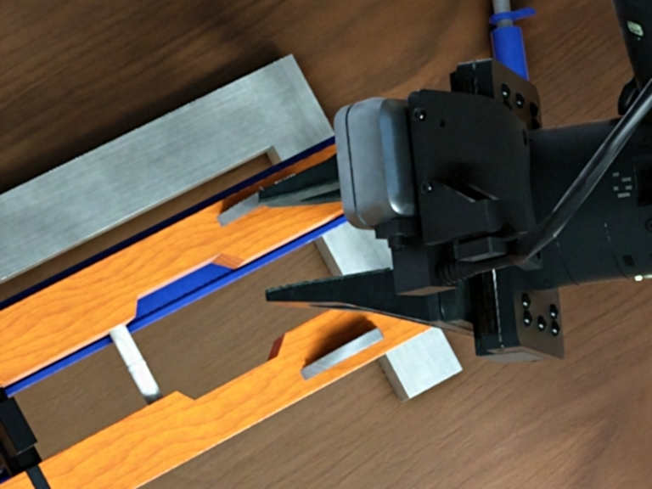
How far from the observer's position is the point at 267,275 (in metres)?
1.237

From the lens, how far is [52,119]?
1.225 m

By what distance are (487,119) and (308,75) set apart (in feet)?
1.276

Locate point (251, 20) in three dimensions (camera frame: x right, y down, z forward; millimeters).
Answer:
(-36, -107, 1261)

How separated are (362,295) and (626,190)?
102 millimetres

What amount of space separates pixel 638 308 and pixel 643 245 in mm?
387

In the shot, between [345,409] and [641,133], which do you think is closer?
[641,133]

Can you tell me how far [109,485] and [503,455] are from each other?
0.929ft

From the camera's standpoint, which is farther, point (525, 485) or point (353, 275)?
point (525, 485)

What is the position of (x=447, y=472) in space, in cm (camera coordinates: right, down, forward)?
(5.8, 10.8, 124.1)

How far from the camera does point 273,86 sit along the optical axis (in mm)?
1240

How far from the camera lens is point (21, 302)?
102.8 cm

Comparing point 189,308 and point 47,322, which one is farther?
point 189,308

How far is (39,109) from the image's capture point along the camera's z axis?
4.015ft

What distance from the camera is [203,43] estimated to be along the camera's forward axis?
49.29 inches

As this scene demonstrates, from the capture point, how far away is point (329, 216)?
42.12 inches

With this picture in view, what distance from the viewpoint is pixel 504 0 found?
1285mm
